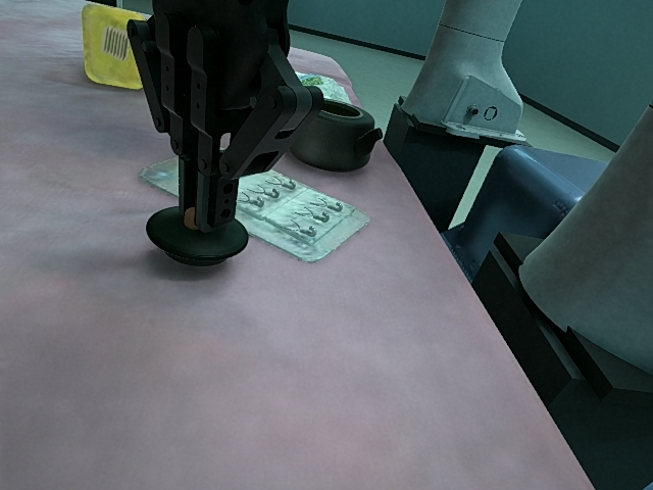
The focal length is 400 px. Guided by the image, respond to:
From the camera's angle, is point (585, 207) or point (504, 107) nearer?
point (585, 207)

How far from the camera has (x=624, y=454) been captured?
0.997 ft

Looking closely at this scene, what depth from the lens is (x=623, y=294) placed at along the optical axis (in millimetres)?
252

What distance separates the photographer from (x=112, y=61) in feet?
1.60

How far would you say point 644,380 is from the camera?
244mm

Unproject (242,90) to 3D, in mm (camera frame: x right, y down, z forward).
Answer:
(-38, -69, 181)

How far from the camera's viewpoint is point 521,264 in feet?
1.09

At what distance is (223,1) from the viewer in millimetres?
165

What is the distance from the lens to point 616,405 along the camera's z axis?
268mm

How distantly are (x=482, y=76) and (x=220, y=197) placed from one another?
56.7 centimetres

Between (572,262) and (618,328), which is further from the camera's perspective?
(572,262)

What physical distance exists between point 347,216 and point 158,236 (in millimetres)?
165

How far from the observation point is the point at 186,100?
0.671ft

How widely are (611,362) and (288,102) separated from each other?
24.9 centimetres

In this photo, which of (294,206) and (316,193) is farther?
(316,193)

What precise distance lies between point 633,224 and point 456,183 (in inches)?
19.38

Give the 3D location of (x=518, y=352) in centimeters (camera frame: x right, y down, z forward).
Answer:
(14.5, 8.1, 30.4)
